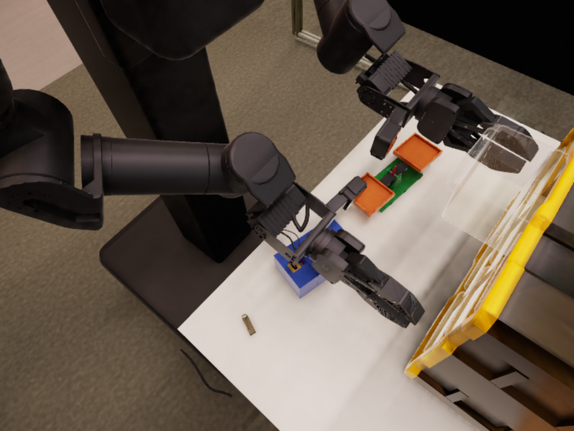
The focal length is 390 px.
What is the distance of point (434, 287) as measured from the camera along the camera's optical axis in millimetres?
695

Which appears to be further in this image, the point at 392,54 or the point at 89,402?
the point at 89,402

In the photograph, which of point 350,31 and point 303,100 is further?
point 303,100

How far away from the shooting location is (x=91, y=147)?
47.3 centimetres

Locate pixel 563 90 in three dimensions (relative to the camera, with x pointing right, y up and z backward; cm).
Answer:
(123.8, 56.0, -175.4)

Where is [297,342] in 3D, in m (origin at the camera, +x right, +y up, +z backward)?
(0.017, -0.212, -0.657)

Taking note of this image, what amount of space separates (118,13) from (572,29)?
72.42 inches

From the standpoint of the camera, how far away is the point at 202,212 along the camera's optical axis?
913mm

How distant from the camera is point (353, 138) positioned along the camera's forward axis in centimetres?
168.1

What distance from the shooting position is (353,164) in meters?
0.841

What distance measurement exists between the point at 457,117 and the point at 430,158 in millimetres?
205

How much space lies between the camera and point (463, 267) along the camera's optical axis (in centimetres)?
71.2

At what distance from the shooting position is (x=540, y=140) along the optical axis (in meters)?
0.854

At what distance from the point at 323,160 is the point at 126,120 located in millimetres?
1010

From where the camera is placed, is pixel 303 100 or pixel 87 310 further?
pixel 303 100

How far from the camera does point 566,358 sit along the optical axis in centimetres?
33.2

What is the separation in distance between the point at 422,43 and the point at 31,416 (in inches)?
87.22

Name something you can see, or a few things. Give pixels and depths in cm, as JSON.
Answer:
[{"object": "balance scale", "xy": [401, 170], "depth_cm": 78.4}]
